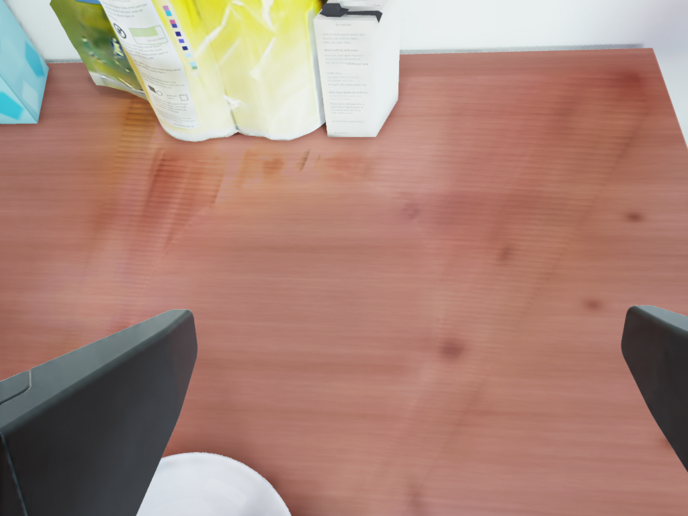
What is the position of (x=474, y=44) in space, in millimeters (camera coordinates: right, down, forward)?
(165, -270, 676)

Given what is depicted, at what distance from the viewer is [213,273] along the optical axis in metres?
0.530

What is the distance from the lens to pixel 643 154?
22.10 inches

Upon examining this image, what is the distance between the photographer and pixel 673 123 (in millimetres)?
580

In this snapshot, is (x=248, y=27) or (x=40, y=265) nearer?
(x=248, y=27)

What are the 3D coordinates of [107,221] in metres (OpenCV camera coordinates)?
(-0.256, -0.040, 0.577)

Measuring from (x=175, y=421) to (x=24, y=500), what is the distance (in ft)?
0.120

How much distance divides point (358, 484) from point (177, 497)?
0.461 ft

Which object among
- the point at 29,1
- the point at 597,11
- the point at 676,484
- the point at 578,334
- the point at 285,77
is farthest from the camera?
the point at 29,1

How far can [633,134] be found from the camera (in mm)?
577

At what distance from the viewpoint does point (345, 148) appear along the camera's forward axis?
60.3 centimetres

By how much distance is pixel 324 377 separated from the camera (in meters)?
0.464

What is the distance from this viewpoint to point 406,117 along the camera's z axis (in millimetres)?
620

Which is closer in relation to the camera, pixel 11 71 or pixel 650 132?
pixel 650 132

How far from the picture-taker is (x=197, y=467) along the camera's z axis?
0.408m

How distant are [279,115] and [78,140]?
0.849ft

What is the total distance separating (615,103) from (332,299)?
15.59 inches
